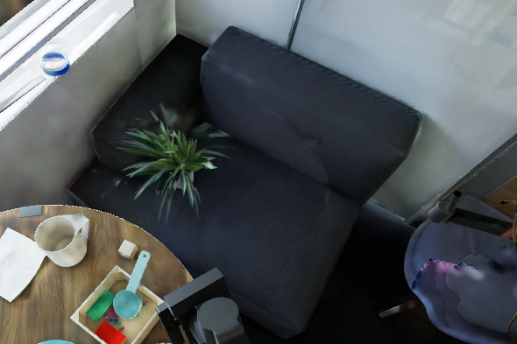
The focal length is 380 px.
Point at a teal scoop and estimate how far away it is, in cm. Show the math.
Pixel: (122, 305)
Endpoints: (120, 316), (150, 257)
Size in pixels = √((150 − 120)² + (316 − 257)²) = 66 px
Actual size ≈ 14.0 cm
Distance = focal length × actual size ÷ size in pixels = 380 × 14.0 ÷ 66 = 80.6 cm
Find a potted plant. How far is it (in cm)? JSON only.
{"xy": [178, 151], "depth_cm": 145.3}
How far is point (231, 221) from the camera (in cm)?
164.3
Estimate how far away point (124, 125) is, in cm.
158.1
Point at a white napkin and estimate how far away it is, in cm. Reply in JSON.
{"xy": [17, 266], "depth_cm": 83.0}
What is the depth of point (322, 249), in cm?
162.7
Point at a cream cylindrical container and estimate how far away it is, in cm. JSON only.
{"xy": [66, 249], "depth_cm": 75.3}
